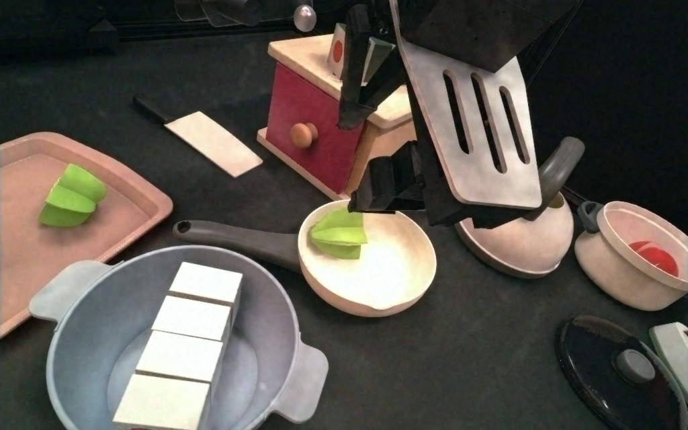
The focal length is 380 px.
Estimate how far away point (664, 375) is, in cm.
32.7
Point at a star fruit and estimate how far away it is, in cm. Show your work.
Location: (338, 224)
Opposite edges: (318, 220), (365, 243)
Size in the image = sqrt((365 - 318)^2 + (243 - 220)^2) = 52 px
Actual size ≈ 4.4 cm
Depth = focal length * actual size / size in the image = 380 * 4.4 / 52 = 32.2 cm
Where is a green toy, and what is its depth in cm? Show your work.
Location: (70, 189)
Opposite edges: (52, 225), (92, 174)
Size in the image = sqrt((92 - 52)^2 + (225 - 174)^2) = 65 px
Actual size ≈ 4.8 cm
Depth = focal length * actual size / size in the image = 380 * 4.8 / 65 = 28.1 cm
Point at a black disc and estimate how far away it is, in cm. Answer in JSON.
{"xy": [613, 359], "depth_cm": 32.0}
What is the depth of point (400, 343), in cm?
29.3
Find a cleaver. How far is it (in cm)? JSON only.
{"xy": [240, 160], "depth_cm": 39.2}
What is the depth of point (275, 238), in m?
0.30
